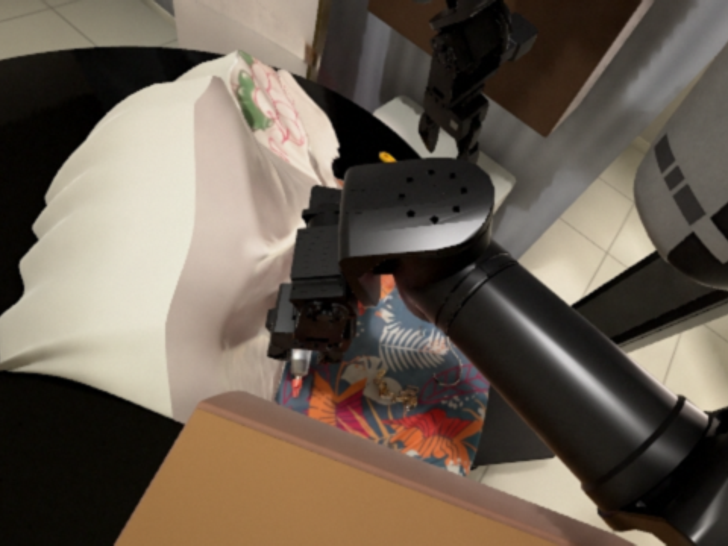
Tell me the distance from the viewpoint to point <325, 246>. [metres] About 0.29 meters
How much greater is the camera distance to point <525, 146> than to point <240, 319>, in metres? About 0.61 meters
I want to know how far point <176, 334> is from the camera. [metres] About 0.40 meters
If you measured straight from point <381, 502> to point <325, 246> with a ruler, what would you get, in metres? About 0.18 meters
